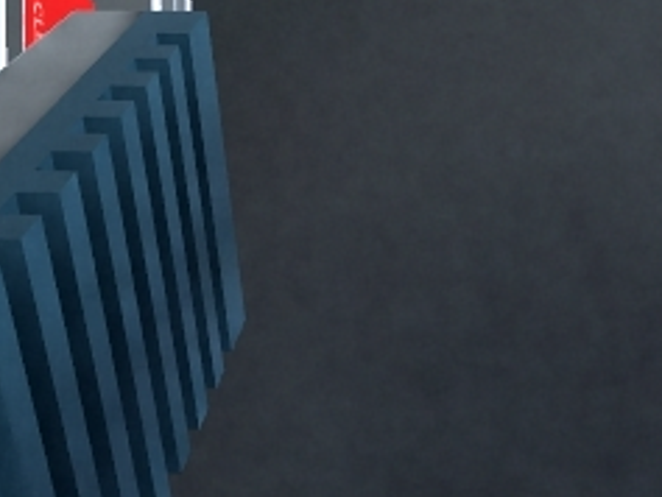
- Tell me the distance from the camera to pixel column 236, row 448. In millimeters, please.
= 169
- depth from camera for pixel column 115, row 431
In millimeters, please.
= 60
- Measure pixel column 115, row 431 to pixel column 624, row 272, straight line. In millimeters, please.
= 111
- What distance separates pixel column 266, row 277 from the camera in millimeters?
= 168
- Pixel column 266, row 277 to pixel column 236, row 448, how far in millimeters?
= 25
- What's the z-distance of pixel column 624, row 272 from the camera in millimeters?
= 158
